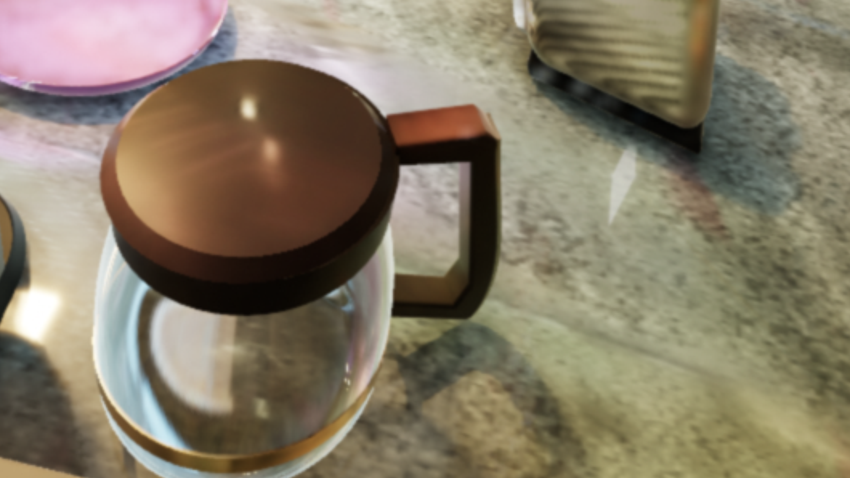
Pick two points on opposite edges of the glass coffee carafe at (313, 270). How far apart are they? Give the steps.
True span ≈ 23.4 cm
Edge pixels: (107, 417), (501, 139)
Span in pixels = √((501 − 107)² + (417 − 139)²) = 482 px
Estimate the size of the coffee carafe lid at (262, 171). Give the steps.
True span ≈ 12.5 cm
Edge pixels: (101, 171), (394, 171)
Span in pixels = 394 − 101 = 293 px
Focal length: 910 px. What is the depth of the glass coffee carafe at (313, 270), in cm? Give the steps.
Depth = focal length × true span / span in pixels = 910 × 23.4 / 482 = 44.2 cm
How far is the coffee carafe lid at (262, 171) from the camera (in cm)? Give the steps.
Depth = focal length × true span / span in pixels = 910 × 12.5 / 293 = 38.8 cm
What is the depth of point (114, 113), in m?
0.638
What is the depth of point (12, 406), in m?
0.493
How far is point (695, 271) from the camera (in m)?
0.622
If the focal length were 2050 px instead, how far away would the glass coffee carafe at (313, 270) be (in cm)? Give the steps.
Depth = focal length × true span / span in pixels = 2050 × 23.4 / 482 = 99.5 cm
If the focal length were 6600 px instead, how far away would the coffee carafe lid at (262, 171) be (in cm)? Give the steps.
Depth = focal length × true span / span in pixels = 6600 × 12.5 / 293 = 281.6 cm
